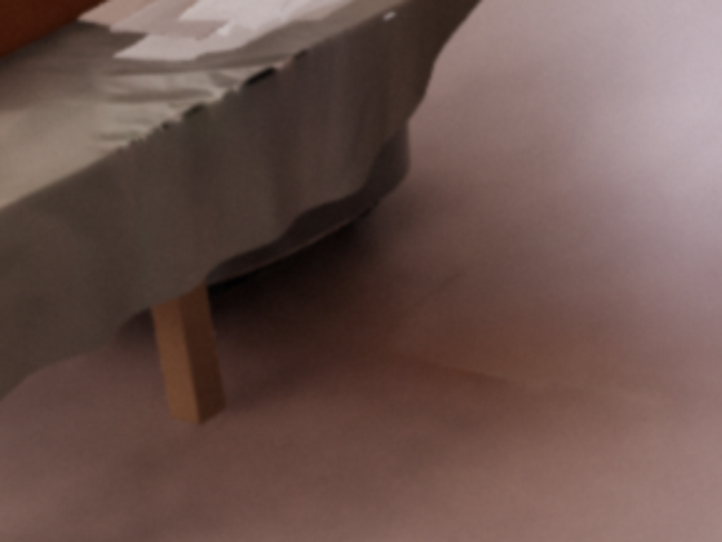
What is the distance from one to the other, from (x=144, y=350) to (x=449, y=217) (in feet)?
1.523

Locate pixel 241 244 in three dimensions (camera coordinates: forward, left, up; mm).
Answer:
(2015, 103, 23)

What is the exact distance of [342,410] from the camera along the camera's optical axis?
248.9 centimetres

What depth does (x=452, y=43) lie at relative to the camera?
140.27 inches

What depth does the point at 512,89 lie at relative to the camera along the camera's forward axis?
3341 millimetres

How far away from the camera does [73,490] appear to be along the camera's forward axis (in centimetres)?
240.0

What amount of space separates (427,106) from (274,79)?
134.0 centimetres

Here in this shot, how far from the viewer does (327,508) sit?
2.300 metres

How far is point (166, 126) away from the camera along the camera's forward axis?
6.233ft

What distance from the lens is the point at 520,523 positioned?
2228 millimetres

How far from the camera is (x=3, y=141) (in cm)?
190.0

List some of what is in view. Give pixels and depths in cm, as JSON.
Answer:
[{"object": "translucent plastic sheet", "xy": [166, 21], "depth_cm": 208.5}]

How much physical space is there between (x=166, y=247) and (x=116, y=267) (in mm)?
57

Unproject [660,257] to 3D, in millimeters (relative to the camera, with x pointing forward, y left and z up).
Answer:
(2744, -347, 16)

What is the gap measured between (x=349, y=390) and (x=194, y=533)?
0.313m

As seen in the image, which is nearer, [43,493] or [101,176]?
[101,176]

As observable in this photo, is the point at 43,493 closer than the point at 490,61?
Yes
